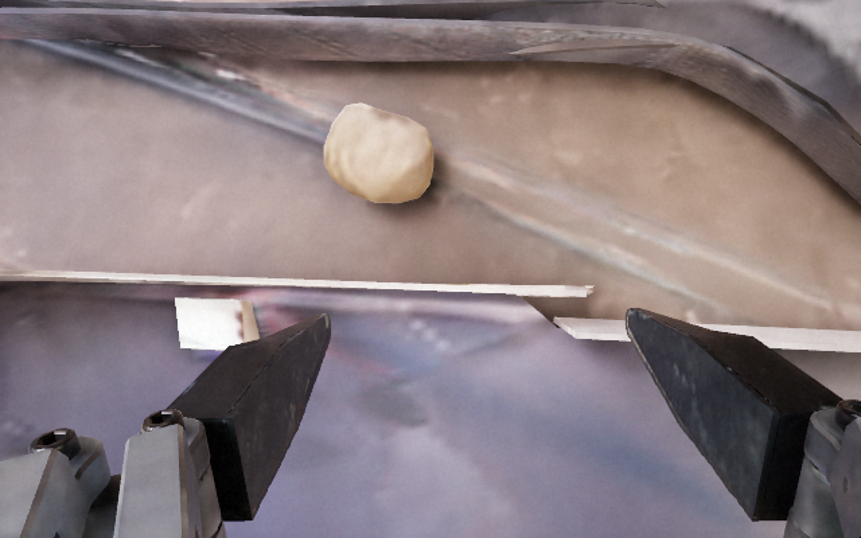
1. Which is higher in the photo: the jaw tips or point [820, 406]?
the jaw tips
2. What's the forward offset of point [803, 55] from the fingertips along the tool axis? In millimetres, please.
109 millimetres
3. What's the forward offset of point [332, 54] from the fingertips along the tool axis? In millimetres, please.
136 millimetres
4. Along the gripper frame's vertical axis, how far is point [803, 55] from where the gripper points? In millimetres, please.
82 millimetres up
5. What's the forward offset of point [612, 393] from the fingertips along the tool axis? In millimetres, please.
71 millimetres
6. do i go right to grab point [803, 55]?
yep
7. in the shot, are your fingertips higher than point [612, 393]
yep
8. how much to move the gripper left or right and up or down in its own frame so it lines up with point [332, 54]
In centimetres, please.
6.9 centimetres left / 8.7 centimetres up
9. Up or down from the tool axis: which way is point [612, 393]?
down
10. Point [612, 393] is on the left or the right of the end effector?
right
